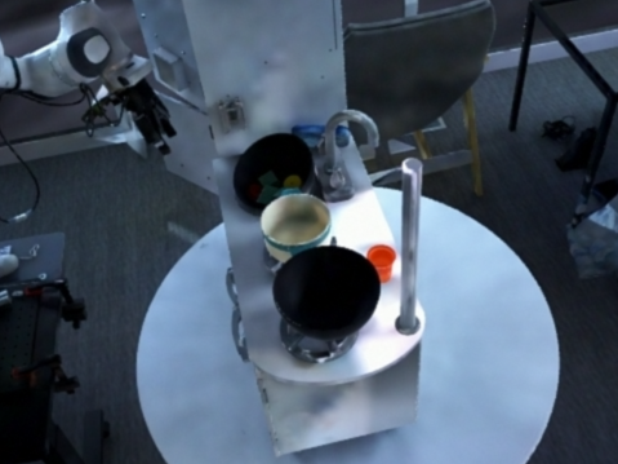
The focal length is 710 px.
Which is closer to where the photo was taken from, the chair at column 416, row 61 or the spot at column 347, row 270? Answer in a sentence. I'd say the spot at column 347, row 270.
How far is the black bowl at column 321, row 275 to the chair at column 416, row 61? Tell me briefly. Roughly 133 centimeters.
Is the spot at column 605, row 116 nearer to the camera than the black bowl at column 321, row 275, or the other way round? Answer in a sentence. The black bowl at column 321, row 275 is closer.
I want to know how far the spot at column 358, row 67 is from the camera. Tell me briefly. Around 230 centimeters.
